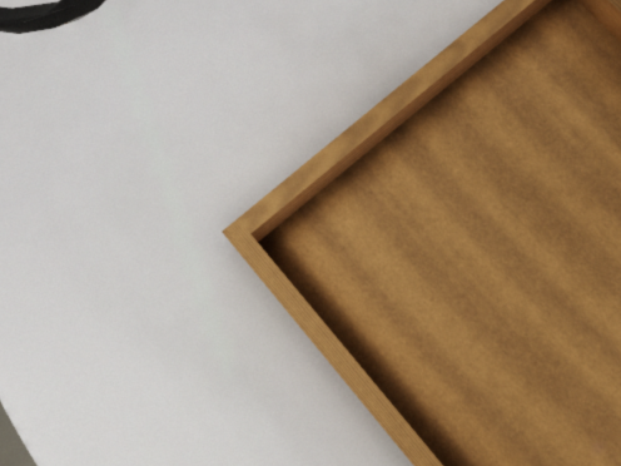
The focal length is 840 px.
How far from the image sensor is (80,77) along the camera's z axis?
0.37 m

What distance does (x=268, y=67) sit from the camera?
361mm

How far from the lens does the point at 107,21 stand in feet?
1.22

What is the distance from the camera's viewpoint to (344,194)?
337mm

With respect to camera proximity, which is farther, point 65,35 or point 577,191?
point 65,35

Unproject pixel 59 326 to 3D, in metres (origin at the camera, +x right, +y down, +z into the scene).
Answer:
(-0.104, 0.039, 0.344)

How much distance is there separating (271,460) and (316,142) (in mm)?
131

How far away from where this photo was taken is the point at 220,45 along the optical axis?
36.5 cm

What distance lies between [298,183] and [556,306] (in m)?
0.11

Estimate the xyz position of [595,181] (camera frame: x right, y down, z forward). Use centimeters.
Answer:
(11.1, -2.0, 33.0)

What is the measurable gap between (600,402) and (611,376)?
0.035 ft

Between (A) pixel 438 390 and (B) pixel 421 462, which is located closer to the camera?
(B) pixel 421 462

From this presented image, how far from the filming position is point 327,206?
337 millimetres

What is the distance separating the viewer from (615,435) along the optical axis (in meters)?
0.31

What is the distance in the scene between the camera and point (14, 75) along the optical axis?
0.37m

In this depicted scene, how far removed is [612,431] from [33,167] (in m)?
0.26

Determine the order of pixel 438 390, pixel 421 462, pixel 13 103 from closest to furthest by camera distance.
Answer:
pixel 421 462 < pixel 438 390 < pixel 13 103
